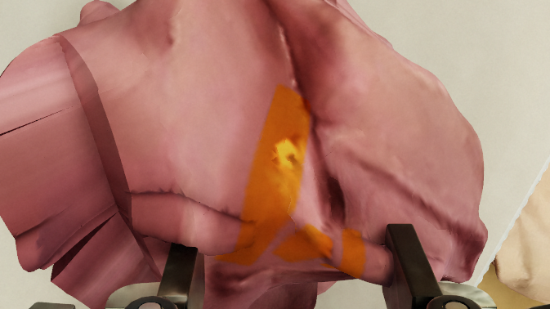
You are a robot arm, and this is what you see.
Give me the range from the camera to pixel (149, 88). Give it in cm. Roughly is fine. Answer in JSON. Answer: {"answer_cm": 19}
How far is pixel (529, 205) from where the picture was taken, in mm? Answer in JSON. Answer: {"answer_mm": 463}
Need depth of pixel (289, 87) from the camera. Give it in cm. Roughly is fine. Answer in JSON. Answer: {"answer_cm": 21}
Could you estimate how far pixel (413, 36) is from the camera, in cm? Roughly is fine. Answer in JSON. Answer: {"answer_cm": 30}
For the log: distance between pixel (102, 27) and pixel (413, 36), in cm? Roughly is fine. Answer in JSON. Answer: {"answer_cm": 15}
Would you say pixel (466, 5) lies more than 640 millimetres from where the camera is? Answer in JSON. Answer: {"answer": false}
